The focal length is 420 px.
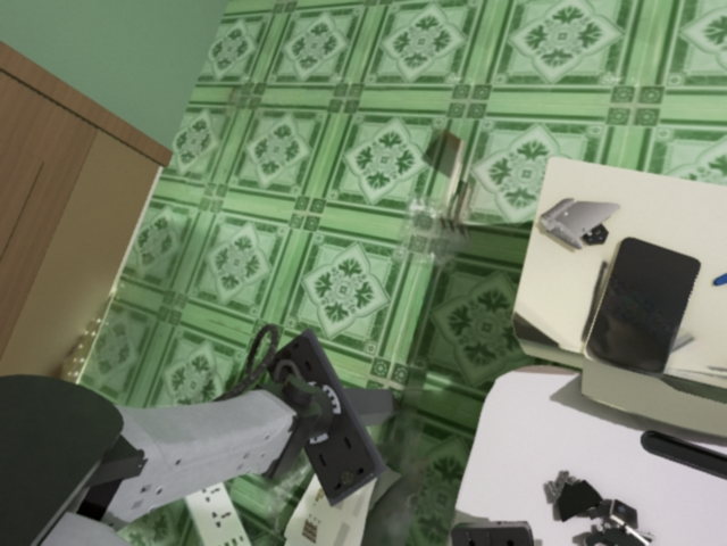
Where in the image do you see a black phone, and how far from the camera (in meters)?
(645,313), 0.467 meters

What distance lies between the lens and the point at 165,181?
3.970 ft

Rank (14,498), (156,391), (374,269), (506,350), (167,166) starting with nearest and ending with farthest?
(14,498) < (506,350) < (374,269) < (156,391) < (167,166)

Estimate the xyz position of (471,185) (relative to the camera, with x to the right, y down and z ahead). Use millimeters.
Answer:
(216, -173, 843)

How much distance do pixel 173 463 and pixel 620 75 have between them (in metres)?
0.928

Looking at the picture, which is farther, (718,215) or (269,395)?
(718,215)

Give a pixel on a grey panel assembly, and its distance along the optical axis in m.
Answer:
(584,221), 0.513 m

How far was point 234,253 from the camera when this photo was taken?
104.0 centimetres

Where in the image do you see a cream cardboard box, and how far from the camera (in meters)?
[692,394], 0.427 meters

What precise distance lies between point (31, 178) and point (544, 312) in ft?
3.541

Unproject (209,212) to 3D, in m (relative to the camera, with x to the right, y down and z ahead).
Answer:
(-0.404, -0.160, 1.110)

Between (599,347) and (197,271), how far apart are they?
0.915 m

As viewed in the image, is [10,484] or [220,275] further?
[220,275]

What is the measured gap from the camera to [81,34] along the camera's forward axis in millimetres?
977

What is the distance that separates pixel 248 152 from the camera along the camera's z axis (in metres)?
1.110

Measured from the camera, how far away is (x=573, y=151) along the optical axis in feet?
2.569

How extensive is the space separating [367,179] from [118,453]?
0.800 meters

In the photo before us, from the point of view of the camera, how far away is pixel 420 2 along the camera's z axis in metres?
1.013

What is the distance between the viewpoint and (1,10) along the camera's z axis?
0.846m

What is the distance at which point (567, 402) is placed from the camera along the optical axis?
1.504 feet
